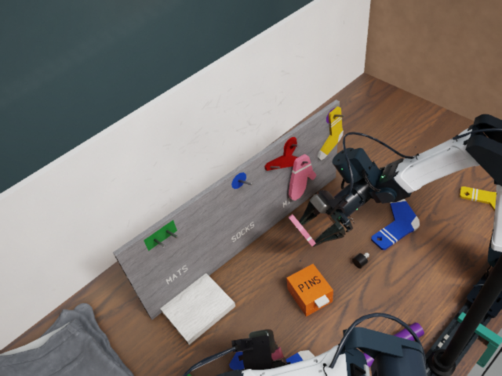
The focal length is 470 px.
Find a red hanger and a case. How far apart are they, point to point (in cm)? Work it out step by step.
Red hanger: at (281, 162), depth ≈ 115.4 cm
Case: at (300, 285), depth ≈ 111.5 cm
Gap in the image plane ≈ 29.8 cm
Depth gap = 115.4 - 111.5 = 3.9 cm
Distance = sqrt(gap in the image plane^2 + depth gap^2) = sqrt(29.8^2 + 3.9^2) = 30.1 cm
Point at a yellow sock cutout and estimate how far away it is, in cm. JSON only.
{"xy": [471, 193], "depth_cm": 130.8}
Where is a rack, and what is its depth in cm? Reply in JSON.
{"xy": [165, 267], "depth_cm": 107.9}
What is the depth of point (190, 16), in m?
1.292
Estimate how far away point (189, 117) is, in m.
1.208
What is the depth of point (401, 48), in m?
1.557
